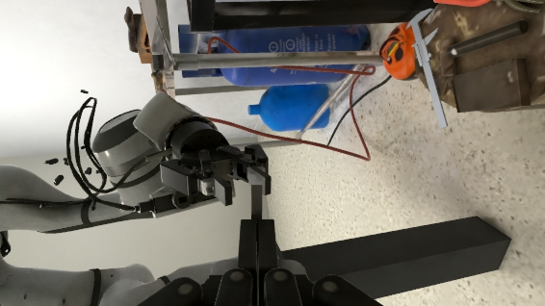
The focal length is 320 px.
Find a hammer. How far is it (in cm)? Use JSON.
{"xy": [497, 37], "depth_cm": 46.6}
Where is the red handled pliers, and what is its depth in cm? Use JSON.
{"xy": [511, 1], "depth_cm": 45.1}
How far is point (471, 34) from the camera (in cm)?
52.6
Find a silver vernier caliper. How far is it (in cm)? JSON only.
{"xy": [421, 42], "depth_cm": 62.1}
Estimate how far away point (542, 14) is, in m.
0.425
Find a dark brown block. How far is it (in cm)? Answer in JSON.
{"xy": [507, 79], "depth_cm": 45.8}
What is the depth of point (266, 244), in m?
0.143
